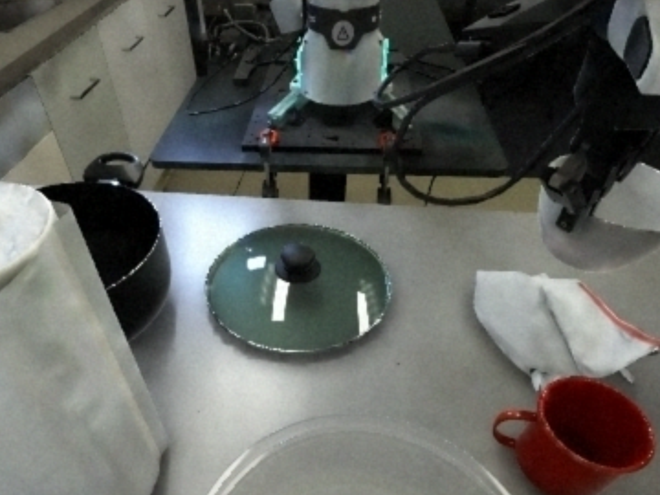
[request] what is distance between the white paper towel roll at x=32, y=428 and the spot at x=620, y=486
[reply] roughly 19.7in
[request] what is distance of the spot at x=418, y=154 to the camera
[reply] roughly 32.2in
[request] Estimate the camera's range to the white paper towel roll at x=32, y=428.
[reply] roughly 9.9in
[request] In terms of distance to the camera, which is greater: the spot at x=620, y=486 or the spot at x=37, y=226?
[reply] the spot at x=620, y=486
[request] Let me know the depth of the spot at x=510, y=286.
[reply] roughly 23.4in
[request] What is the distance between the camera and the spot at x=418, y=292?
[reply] roughly 24.6in
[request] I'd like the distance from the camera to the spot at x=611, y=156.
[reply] roughly 14.8in
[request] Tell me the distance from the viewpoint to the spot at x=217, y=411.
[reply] roughly 18.2in
